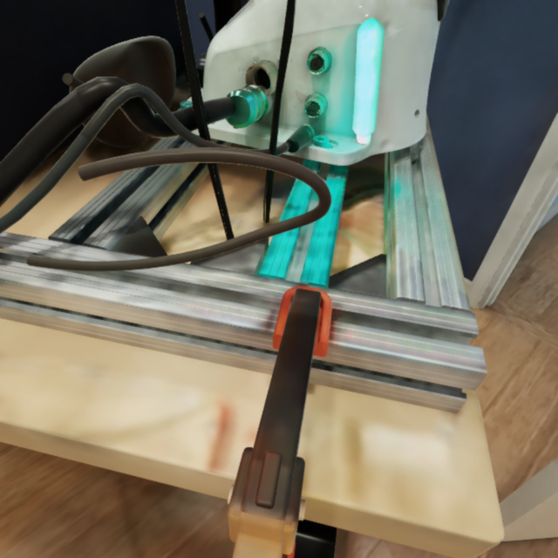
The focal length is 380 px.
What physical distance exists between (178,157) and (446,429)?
17.2 centimetres

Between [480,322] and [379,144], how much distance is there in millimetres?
1102

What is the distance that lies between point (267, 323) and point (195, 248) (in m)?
0.124

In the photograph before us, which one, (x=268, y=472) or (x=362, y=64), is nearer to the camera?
(x=268, y=472)

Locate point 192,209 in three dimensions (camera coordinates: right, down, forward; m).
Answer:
(-0.073, -0.059, 0.317)

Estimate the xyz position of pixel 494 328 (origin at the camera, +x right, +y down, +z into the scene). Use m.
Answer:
(0.684, 0.156, 1.189)

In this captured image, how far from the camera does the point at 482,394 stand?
1.012 meters

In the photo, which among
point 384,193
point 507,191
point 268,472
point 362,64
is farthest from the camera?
point 507,191

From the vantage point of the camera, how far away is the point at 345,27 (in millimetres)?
249

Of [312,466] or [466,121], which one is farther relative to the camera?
[466,121]

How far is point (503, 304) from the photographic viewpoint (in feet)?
4.164

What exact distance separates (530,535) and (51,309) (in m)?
0.925

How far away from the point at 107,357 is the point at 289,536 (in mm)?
149

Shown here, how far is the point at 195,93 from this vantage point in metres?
0.203

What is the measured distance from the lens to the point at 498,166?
3.345ft

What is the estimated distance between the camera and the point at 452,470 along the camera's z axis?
0.168 meters

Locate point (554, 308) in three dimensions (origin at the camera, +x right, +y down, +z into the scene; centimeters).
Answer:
(92.7, 9.8, 126.4)

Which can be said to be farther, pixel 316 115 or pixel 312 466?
pixel 316 115

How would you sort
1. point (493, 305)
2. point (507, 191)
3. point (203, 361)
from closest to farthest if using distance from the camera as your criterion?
point (203, 361)
point (507, 191)
point (493, 305)

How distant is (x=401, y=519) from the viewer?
15.4 centimetres

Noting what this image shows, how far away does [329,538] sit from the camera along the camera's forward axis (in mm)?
625

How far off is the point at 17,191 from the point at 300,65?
0.862ft

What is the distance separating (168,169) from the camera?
294 mm
